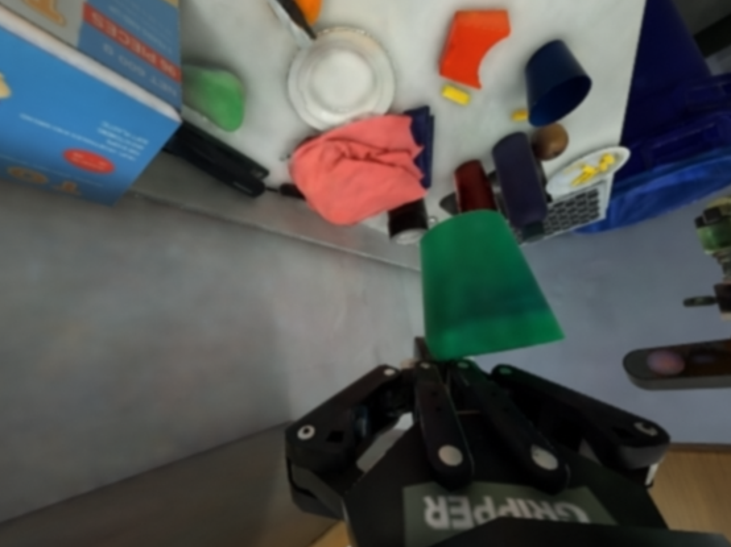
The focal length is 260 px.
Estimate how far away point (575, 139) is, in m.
0.580
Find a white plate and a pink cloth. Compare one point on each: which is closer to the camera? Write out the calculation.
White plate: pixel (354, 82), depth ≈ 37.6 cm
Pink cloth: pixel (385, 152), depth ≈ 48.3 cm
Compare the depths: 37.6 < 48.3
Closer: white plate
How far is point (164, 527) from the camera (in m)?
0.196
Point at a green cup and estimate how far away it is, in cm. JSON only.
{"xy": [496, 301], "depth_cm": 12.8}
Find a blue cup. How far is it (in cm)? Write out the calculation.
Location: (550, 102)
Opposite edges: (530, 58), (568, 113)
Size in the image = √((568 - 530)² + (113 - 58)²) = 67 px
True size ≈ 10.1 cm
Depth = focal length · true size / size in the image = 260 · 10.1 / 67 = 39.2 cm
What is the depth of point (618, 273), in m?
1.412
